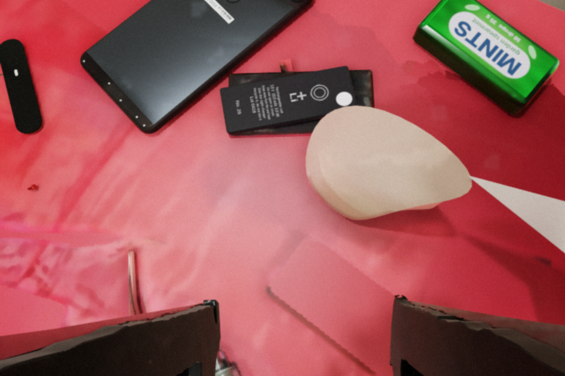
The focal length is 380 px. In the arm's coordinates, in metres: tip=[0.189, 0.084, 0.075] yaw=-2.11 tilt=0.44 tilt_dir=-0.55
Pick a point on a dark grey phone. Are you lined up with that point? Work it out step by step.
Dark grey phone: pixel (194, 41)
Where the gripper would land: (313, 300)
Offset right in the image ≈ -0.082 m
Offset up in the image ≈ 0.174 m
Image right, in the arm's axes = (cos(yaw), sin(yaw)) = (cos(-2.11), sin(-2.11)) = (-0.513, -0.858)
Image up, in the arm's axes = (-sin(yaw), cos(yaw)) = (0.858, -0.513)
Move = offset right · image right + offset up · image up = -0.082 · (-0.513, -0.858) + 0.174 · (0.858, -0.513) = (0.191, -0.019) m
Target = tip + move = (0.189, 0.084) + (0.191, -0.019) = (0.380, 0.065) m
Length of the move = √(0.191² + (-0.019)²) = 0.192 m
Lined up (within 0.02 m)? 0.192 ≥ 0.02, so no
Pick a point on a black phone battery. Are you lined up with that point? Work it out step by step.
Black phone battery: pixel (334, 85)
Where the gripper would land: (313, 300)
Offset right in the image ≈ 0.014 m
Offset up in the image ≈ 0.142 m
Image right, in the arm's axes = (cos(yaw), sin(yaw)) = (cos(-2.11), sin(-2.11)) = (-0.513, -0.858)
Image up, in the arm's axes = (-sin(yaw), cos(yaw)) = (0.858, -0.513)
Move = offset right · image right + offset up · image up = 0.014 · (-0.513, -0.858) + 0.142 · (0.858, -0.513) = (0.115, -0.085) m
Target = tip + move = (0.189, 0.084) + (0.115, -0.085) = (0.304, -0.001) m
Length of the move = √(0.115² + (-0.085)²) = 0.143 m
Lined up (within 0.02 m)? 0.143 ≥ 0.02, so no
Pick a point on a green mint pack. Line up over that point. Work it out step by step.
Green mint pack: pixel (510, 59)
Where the gripper would land: (313, 300)
Offset right in the image ≈ 0.129 m
Offset up in the image ≈ 0.154 m
Image right, in the arm's axes = (cos(yaw), sin(yaw)) = (cos(-2.11), sin(-2.11)) = (-0.513, -0.858)
Image up, in the arm's axes = (-sin(yaw), cos(yaw)) = (0.858, -0.513)
Move = offset right · image right + offset up · image up = 0.129 · (-0.513, -0.858) + 0.154 · (0.858, -0.513) = (0.066, -0.190) m
Target = tip + move = (0.189, 0.084) + (0.066, -0.190) = (0.255, -0.106) m
Length of the move = √(0.066² + (-0.190)²) = 0.201 m
Lined up before moving (within 0.02 m)? 0.201 ≥ 0.02, so no
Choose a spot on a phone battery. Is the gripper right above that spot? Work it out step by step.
Phone battery: pixel (285, 132)
Where the gripper would land: (313, 300)
Offset right in the image ≈ -0.019 m
Offset up in the image ≈ 0.112 m
Image right, in the arm's axes = (cos(yaw), sin(yaw)) = (cos(-2.11), sin(-2.11)) = (-0.513, -0.858)
Image up, in the arm's axes = (-sin(yaw), cos(yaw)) = (0.858, -0.513)
Move = offset right · image right + offset up · image up = -0.019 · (-0.513, -0.858) + 0.112 · (0.858, -0.513) = (0.106, -0.041) m
Target = tip + move = (0.189, 0.084) + (0.106, -0.041) = (0.295, 0.043) m
Length of the move = √(0.106² + (-0.041)²) = 0.114 m
Lined up (within 0.02 m)? 0.114 ≥ 0.02, so no
